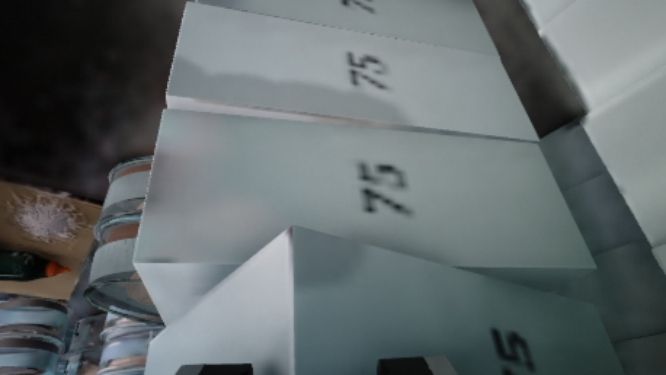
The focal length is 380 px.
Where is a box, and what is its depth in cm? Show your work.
Pixel: (297, 54)
Endpoints: (174, 54), (514, 88)
Size in pixels = √((514 - 174)² + (88 - 54)²) = 342 px
Actual size ≈ 16.9 cm
Distance = focal length · actual size / size in pixels = 380 · 16.9 / 342 = 18.8 cm
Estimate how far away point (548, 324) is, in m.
0.152
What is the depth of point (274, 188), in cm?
14.0
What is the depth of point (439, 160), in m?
0.165
